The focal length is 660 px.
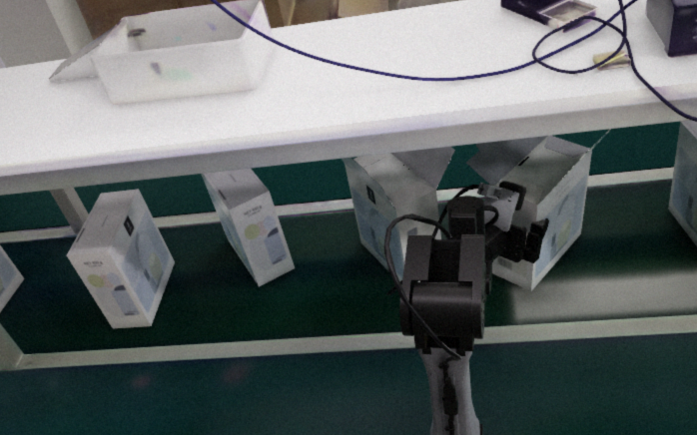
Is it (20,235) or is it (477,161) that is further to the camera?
(20,235)

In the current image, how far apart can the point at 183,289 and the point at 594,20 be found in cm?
95.8

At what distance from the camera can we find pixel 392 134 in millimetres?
955

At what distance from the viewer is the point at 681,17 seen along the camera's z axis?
89.6 cm

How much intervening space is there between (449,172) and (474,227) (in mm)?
584

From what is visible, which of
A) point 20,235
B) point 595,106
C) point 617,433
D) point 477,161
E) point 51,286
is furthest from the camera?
point 20,235

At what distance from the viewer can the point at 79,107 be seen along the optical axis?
1.151 m

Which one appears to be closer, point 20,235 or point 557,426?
point 557,426

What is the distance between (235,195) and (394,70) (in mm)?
426

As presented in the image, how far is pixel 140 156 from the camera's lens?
1.016 metres

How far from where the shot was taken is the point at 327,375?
3.912 ft

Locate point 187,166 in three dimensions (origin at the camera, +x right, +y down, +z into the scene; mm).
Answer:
(-248, -79, 1015)

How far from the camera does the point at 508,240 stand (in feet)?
3.654

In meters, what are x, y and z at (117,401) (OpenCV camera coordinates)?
(-0.430, 0.342, 1.229)

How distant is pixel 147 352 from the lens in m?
1.307

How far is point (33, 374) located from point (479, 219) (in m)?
0.932

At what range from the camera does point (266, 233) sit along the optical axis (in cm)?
133.5
